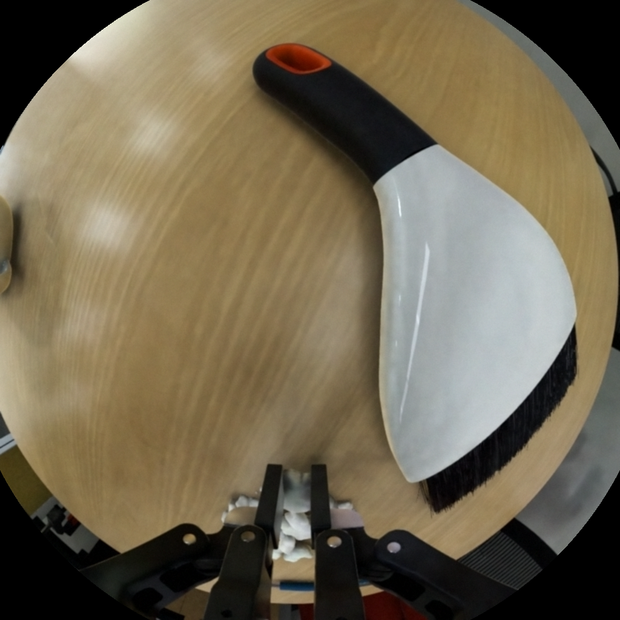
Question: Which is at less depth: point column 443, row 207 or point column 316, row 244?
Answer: point column 443, row 207

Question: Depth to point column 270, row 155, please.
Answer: 9.8 centimetres

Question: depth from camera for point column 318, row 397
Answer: 10.9 centimetres

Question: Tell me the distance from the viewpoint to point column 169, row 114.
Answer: 9.3 centimetres

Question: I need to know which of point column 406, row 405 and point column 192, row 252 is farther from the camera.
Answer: point column 192, row 252

